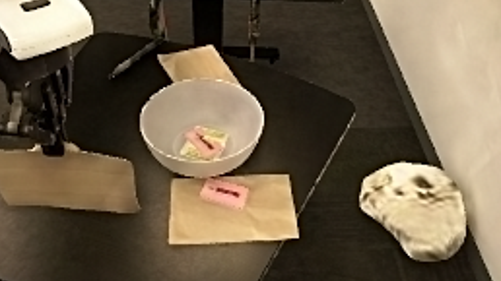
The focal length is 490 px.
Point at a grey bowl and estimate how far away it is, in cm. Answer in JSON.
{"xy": [220, 111], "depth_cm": 76.8}
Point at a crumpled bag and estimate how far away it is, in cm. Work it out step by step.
Position in the image: (418, 223)
Opposite edges: (381, 168), (460, 247)
Apparent size = sqrt((460 - 381)^2 + (247 - 168)^2) = 112 px
Physical size: about 37.7 cm
Depth = focal length * physical size / apparent size = 490 * 37.7 / 112 = 164.9 cm
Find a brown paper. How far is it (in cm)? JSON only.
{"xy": [30, 169], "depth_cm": 57.3}
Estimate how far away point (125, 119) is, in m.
0.758
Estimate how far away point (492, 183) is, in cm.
160.7
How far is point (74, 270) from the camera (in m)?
0.568
